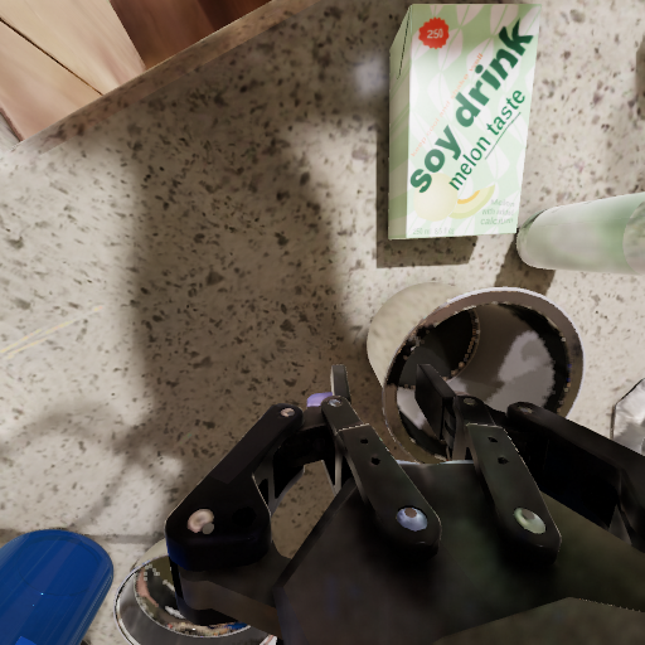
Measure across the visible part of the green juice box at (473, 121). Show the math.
Real span ≈ 7.4 cm
Opposite edges: (389, 120), (528, 122)
Span in pixels = √((528 - 389)² + (122 - 120)²) = 139 px
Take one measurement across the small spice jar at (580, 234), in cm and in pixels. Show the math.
Real span ≈ 3.9 cm
Opposite edges: (580, 203), (580, 271)
Span in pixels = 271 - 203 = 68 px
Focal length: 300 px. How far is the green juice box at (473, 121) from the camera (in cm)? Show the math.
Distance from the camera = focal length · real span / span in pixels = 300 · 7.4 / 139 = 16.0 cm
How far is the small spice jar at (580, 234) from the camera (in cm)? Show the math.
Distance from the camera = focal length · real span / span in pixels = 300 · 3.9 / 68 = 17.2 cm
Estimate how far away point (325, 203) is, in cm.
19.9
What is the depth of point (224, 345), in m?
0.22
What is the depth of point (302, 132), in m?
0.19
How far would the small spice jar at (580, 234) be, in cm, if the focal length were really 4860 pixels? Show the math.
Distance from the camera = focal length · real span / span in pixels = 4860 · 3.9 / 68 = 278.7 cm
